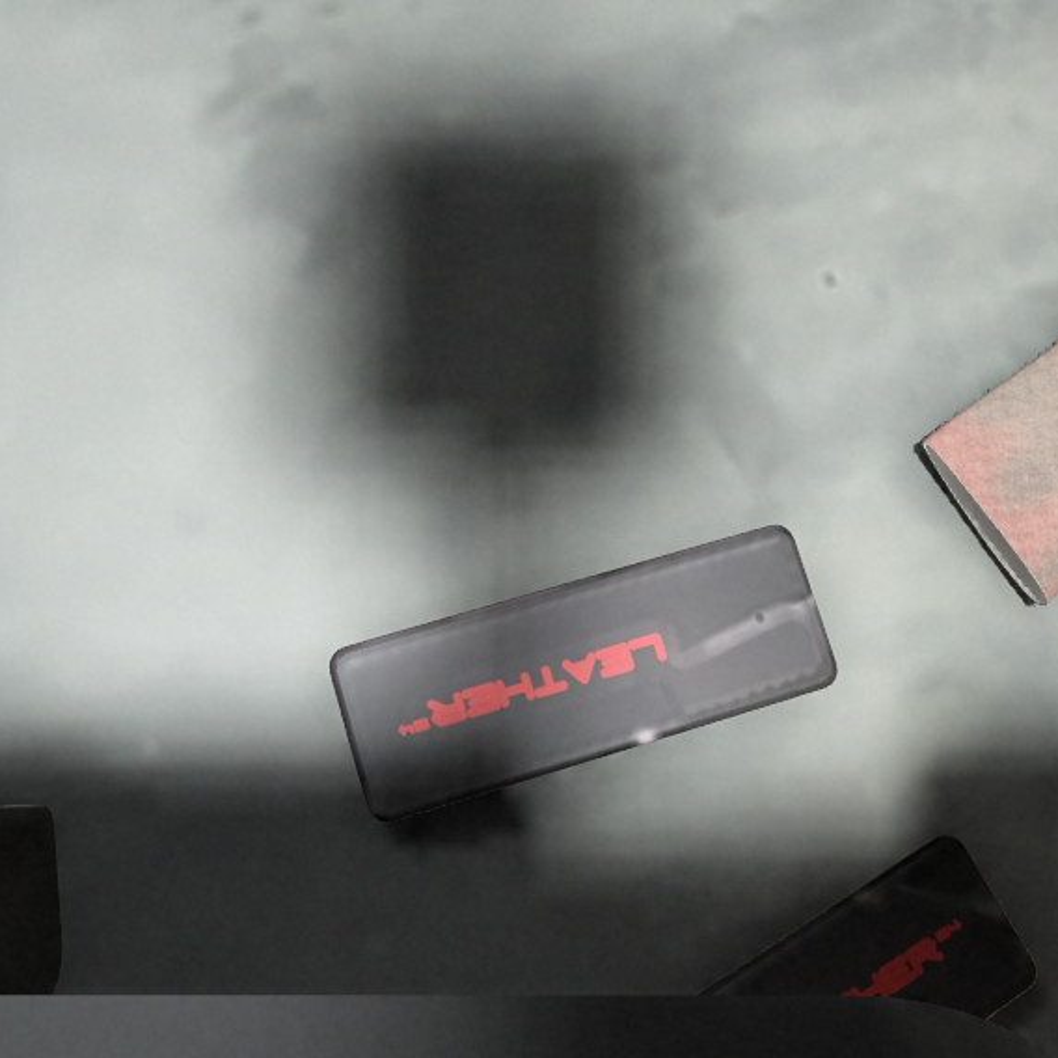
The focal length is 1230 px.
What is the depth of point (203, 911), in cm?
15.8
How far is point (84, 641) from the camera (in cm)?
16.2
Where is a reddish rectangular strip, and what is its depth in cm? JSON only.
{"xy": [1030, 500], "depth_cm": 17.0}
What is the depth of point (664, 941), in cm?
16.3
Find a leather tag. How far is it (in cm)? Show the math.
Pixel: (501, 677)
Endpoints: (348, 740), (815, 600)
Size in pixels = sqrt((815 - 348)^2 + (740 - 600)^2) = 488 px
Physical size ≈ 6.6 cm
Distance = focal length * physical size / size in pixels = 1230 * 6.6 / 488 = 16.6 cm
